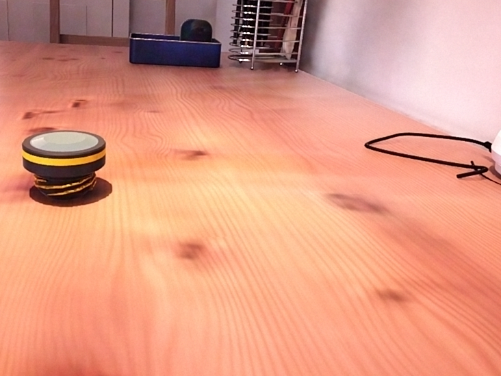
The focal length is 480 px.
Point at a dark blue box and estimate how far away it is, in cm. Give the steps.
Position in the image: (169, 44)
Opposite edges: (129, 48), (220, 53)
Apparent span = √((220 - 129)² + (53 - 48)²) = 91 px
Physical span ≈ 16.8 cm
Distance from the camera = focal length · physical span / apparent span = 480 · 16.8 / 91 = 88.6 cm
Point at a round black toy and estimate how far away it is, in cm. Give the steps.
Position in the image: (63, 174)
Opposite edges: (22, 165), (104, 165)
Apparent span = 104 - 22 = 82 px
Physical span ≈ 4.9 cm
Distance from the camera = focal length · physical span / apparent span = 480 · 4.9 / 82 = 28.7 cm
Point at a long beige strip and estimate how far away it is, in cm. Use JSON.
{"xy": [296, 11], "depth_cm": 88.9}
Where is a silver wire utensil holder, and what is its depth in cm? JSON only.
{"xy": [271, 59], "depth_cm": 93.8}
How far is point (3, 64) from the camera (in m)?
0.784
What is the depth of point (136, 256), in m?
0.249
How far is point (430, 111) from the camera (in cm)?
62.8
